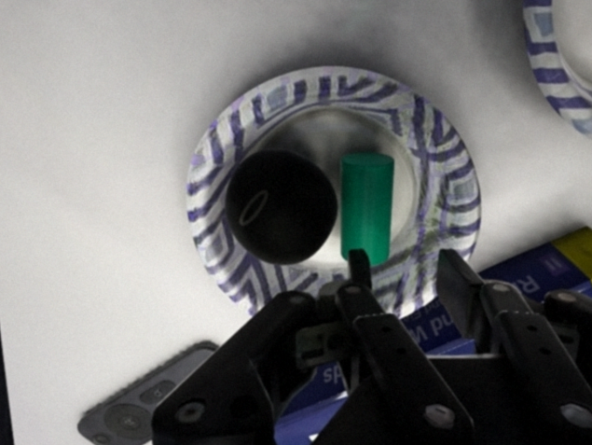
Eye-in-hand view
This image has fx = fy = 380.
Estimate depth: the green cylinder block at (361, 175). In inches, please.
7.5 inches

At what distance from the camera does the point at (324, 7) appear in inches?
7.3 inches

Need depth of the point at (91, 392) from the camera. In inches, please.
12.4 inches

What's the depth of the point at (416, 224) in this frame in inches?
8.9 inches

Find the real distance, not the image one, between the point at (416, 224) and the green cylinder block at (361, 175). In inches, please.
2.3 inches

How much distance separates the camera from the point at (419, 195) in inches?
8.6 inches

